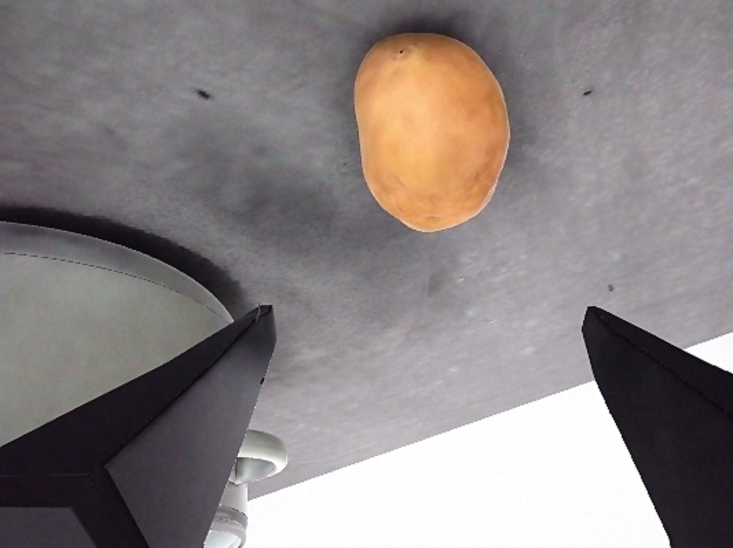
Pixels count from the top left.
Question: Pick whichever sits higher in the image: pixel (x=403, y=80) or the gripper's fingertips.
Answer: pixel (x=403, y=80)

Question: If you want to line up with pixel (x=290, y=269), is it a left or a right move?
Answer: left

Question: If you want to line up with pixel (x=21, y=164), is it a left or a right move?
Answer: left

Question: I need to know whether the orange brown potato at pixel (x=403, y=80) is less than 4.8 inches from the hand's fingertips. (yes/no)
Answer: yes

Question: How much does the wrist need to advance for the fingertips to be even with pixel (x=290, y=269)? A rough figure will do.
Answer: 6 inches

